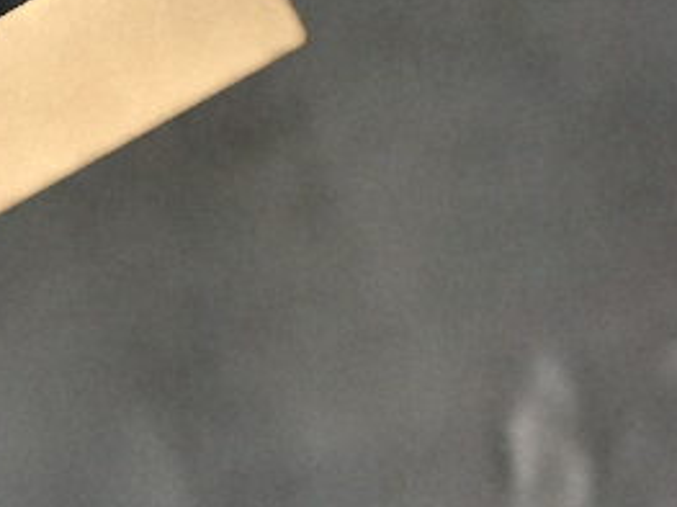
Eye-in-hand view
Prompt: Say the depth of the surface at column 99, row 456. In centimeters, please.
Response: 19.4

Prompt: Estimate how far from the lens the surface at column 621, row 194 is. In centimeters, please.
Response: 19.3

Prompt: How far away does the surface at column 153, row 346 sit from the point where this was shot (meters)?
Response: 0.192

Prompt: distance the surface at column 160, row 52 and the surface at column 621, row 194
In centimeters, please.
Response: 10.1

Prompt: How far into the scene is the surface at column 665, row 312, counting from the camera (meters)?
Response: 0.196

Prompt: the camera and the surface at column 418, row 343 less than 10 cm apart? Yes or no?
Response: No

